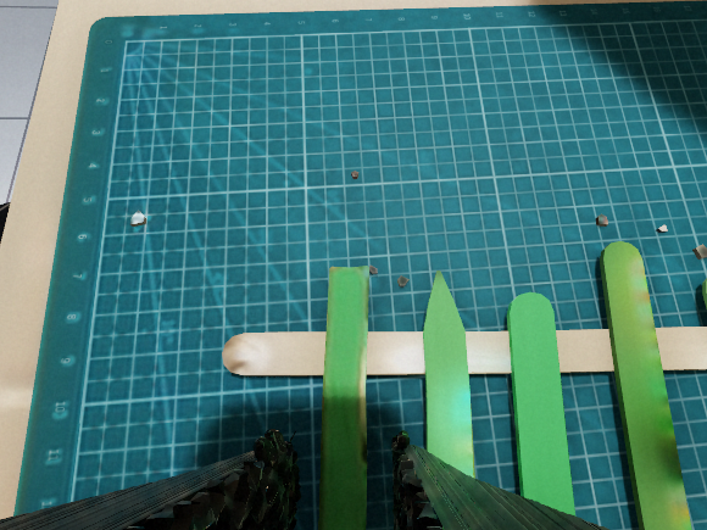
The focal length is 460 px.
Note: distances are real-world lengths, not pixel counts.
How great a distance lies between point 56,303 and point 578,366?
0.122 metres

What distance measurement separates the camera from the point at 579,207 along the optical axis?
0.115m

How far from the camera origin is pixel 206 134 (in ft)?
0.413

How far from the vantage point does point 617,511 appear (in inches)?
3.69

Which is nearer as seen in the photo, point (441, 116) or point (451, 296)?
point (451, 296)

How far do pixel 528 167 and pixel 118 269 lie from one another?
0.350ft

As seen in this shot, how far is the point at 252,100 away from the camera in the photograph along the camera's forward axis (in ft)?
0.422

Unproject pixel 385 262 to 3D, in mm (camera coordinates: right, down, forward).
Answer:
(9, -1, 113)

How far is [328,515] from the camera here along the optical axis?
3.65 inches

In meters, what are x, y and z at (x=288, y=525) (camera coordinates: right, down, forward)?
(-0.011, 0.047, 0.085)

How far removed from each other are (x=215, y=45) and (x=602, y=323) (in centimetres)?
12.9

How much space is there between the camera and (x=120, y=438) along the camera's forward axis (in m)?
0.103

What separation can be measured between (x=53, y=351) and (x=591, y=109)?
0.150 meters

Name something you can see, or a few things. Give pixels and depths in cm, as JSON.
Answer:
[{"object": "pale stick", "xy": [238, 357], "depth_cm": 10.5}]

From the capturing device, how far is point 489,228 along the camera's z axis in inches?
4.51

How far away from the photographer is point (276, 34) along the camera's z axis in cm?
13.6

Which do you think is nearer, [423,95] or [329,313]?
[329,313]
